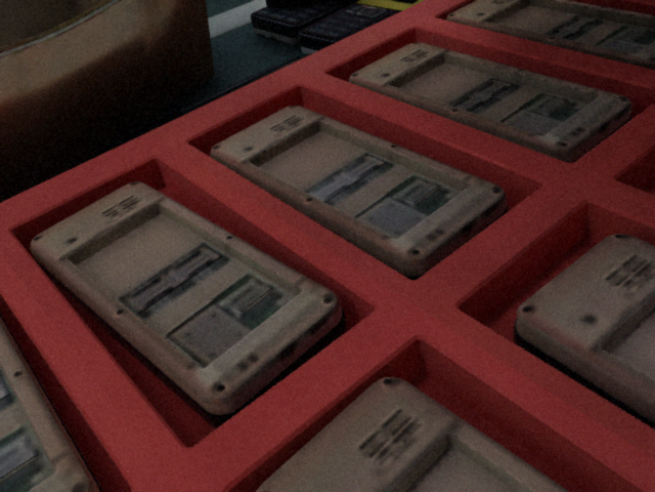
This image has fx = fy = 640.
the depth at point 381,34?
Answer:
32.1 centimeters
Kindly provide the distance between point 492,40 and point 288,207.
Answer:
14.5 centimeters
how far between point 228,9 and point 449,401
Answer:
40.2 centimeters
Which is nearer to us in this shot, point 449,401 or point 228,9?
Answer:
Point 449,401
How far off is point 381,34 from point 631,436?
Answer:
24.0 centimeters
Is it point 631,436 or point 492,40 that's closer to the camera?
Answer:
Point 631,436
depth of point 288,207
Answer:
21.7 centimeters
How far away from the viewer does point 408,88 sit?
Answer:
28.3 centimeters
